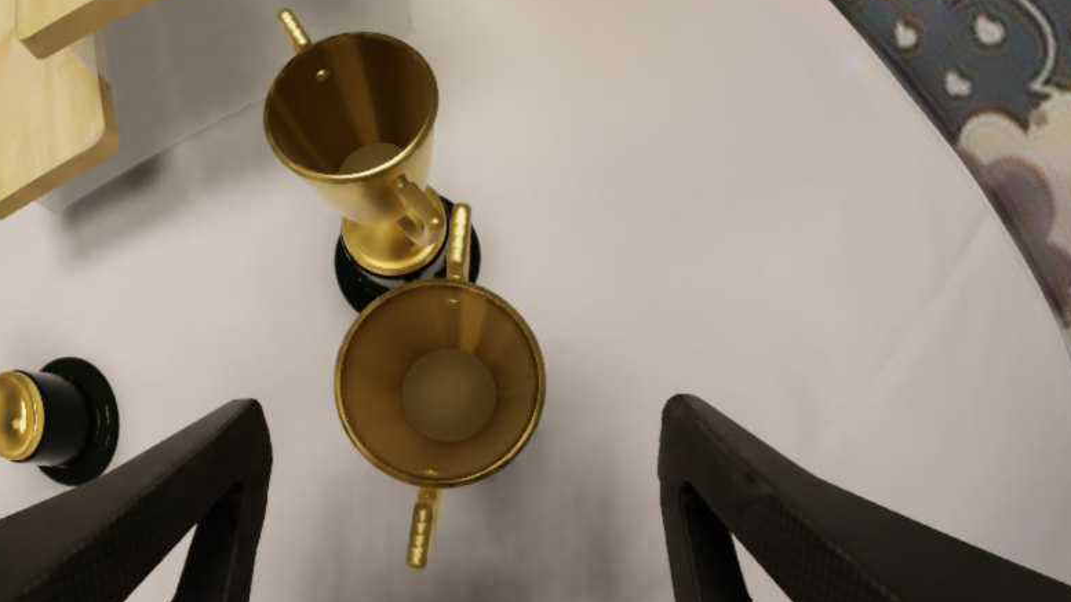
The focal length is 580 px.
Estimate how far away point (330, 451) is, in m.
0.170
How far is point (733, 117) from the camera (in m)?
0.205
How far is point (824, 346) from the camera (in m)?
0.178
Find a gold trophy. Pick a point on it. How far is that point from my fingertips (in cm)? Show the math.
Where the fingertips would meet: at (463, 428), depth ≈ 9.5 cm
Gold trophy: at (434, 415), depth ≈ 12.1 cm
Ahead = object depth − fingertip depth = 12.1 − 9.5 = 2.6 cm
Right of the fingertips ≈ -0.6 cm
Down from the fingertips ≈ 0.5 cm
Total distance = √(ahead² + right² + down²) = √(2.6² + (-0.6)² + 0.5²) = 2.7 cm
